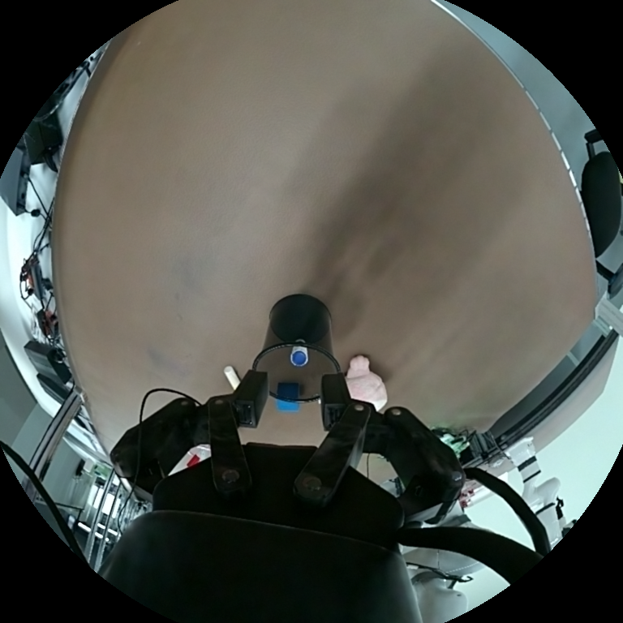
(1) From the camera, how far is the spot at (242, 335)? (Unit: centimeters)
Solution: 32.2 centimeters, roughly.
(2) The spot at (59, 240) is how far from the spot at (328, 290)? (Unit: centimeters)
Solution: Estimated: 48.0 centimeters.
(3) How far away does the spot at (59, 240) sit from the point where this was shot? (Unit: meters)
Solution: Approximately 0.223 meters.
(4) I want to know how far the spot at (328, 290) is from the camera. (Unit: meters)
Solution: About 0.283 meters.
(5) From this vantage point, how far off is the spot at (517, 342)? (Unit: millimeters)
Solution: It's about 338 millimeters away.
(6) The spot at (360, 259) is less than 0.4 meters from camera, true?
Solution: Yes
